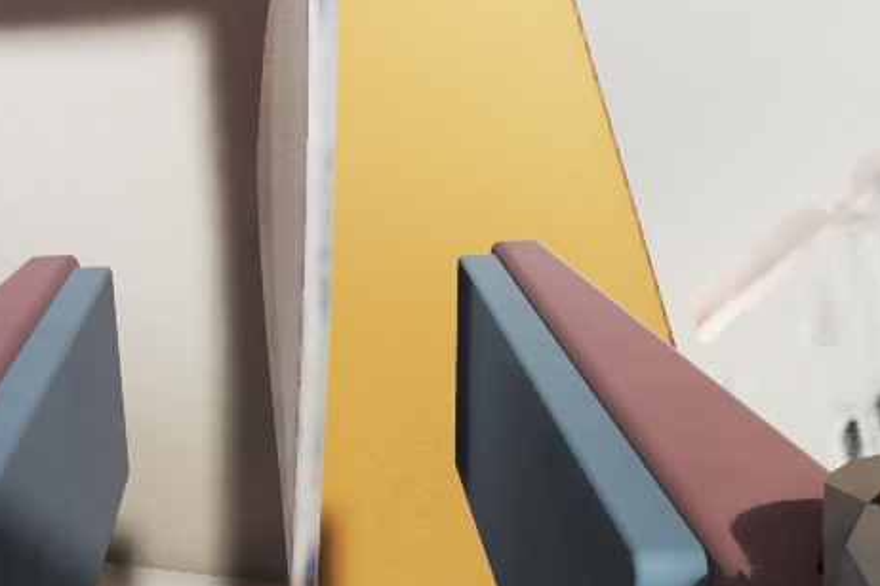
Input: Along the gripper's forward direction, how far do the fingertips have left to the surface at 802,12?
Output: 124 mm
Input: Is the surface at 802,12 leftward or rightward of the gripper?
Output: right
